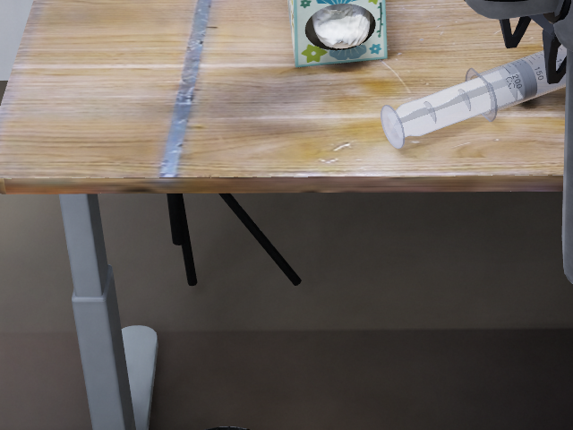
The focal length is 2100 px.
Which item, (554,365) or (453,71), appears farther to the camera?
(554,365)

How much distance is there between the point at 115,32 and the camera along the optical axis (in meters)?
2.598

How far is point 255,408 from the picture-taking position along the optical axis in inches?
130.49

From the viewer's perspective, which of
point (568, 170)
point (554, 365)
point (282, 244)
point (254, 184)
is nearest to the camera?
point (568, 170)

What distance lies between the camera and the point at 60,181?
7.793 ft

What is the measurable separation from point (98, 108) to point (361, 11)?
1.082 ft

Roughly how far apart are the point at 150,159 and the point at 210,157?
0.224 feet

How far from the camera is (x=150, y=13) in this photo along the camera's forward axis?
103.43 inches

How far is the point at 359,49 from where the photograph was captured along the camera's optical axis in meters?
2.502

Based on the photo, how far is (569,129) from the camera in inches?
80.25

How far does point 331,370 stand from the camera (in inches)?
132.76

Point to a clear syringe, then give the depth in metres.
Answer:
(526,72), 2.399 metres

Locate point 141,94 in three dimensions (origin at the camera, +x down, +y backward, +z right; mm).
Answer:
(-143, -2490, -172)

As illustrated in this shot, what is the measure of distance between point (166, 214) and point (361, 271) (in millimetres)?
386

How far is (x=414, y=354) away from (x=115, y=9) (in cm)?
98.6

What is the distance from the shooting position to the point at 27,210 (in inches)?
147.62

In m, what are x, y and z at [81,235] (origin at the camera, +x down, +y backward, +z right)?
(0.028, -2.882, -0.281)

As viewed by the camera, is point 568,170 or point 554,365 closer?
point 568,170
